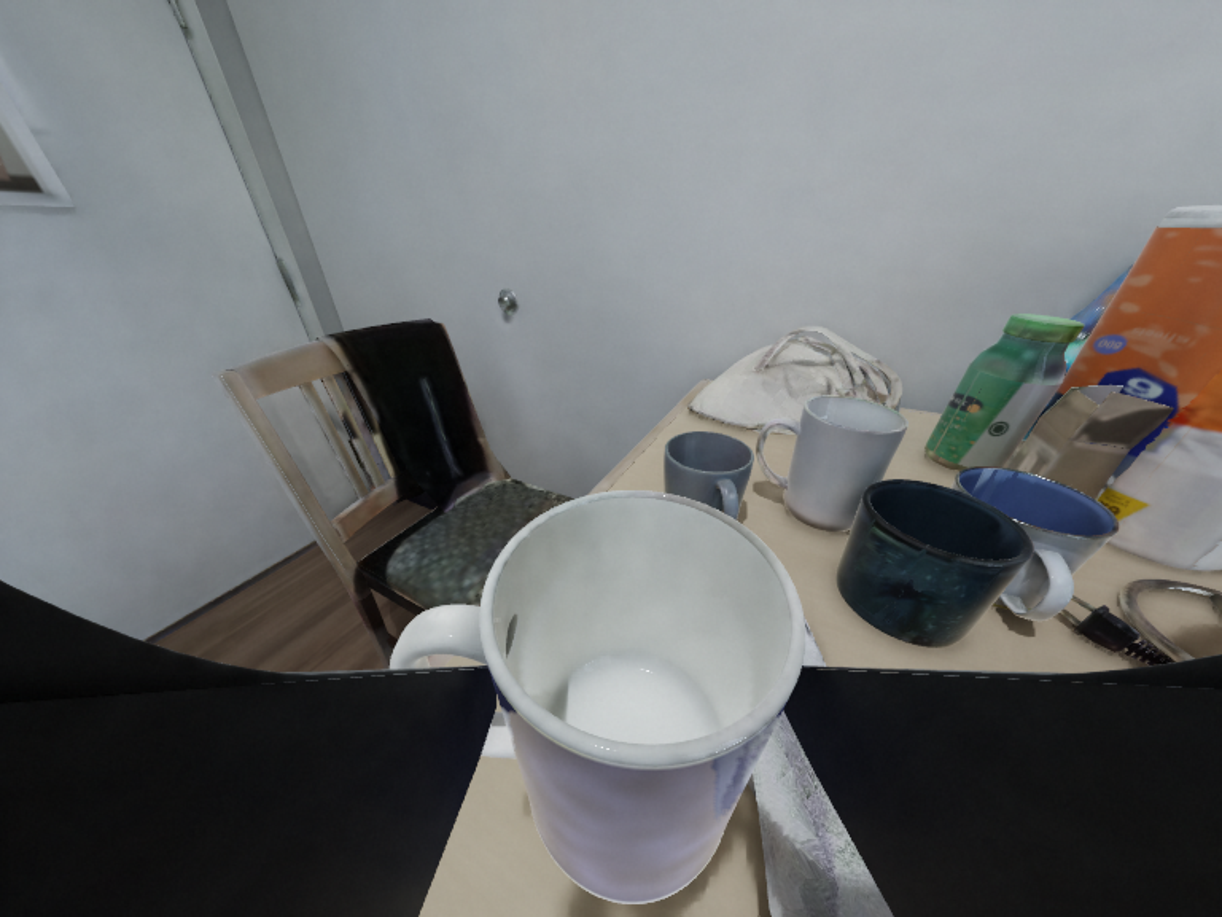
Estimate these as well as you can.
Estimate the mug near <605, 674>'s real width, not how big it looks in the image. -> 3.2 inches
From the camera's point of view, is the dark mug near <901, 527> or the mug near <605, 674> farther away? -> the dark mug
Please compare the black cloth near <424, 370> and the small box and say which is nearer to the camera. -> the small box
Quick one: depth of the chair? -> 33.6 inches
